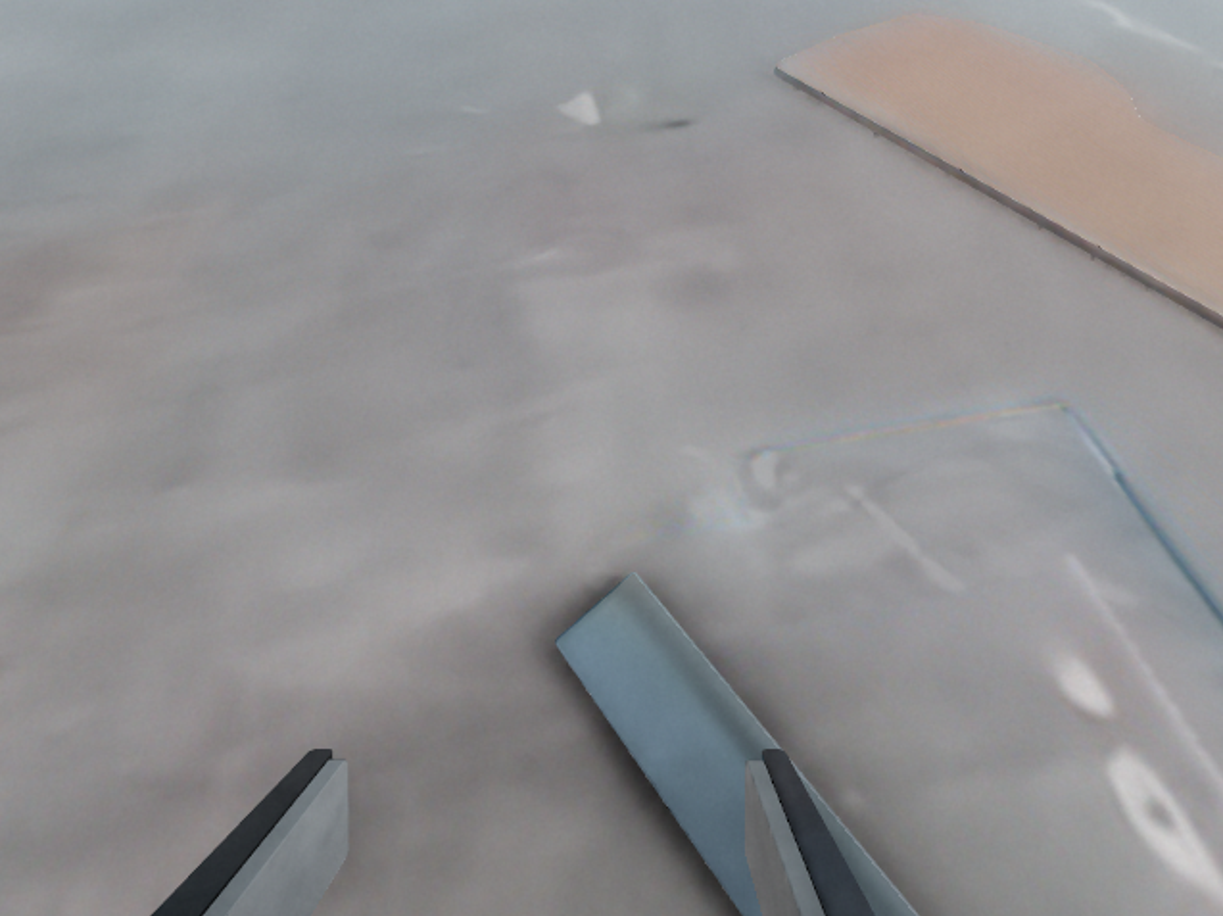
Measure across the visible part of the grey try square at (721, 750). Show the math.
True size ≈ 3.2 cm
Edge pixels: (658, 794), (761, 724)
Size in pixels = √((761 − 658)² + (794 − 724)²) = 125 px
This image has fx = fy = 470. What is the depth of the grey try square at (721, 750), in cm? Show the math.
Depth = focal length × true size ÷ size in pixels = 470 × 3.2 ÷ 125 = 12.0 cm
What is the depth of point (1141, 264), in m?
0.236
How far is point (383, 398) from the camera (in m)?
0.195
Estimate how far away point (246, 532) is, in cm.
16.5
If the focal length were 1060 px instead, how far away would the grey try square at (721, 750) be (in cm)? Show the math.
Depth = focal length × true size ÷ size in pixels = 1060 × 3.2 ÷ 125 = 27.1 cm
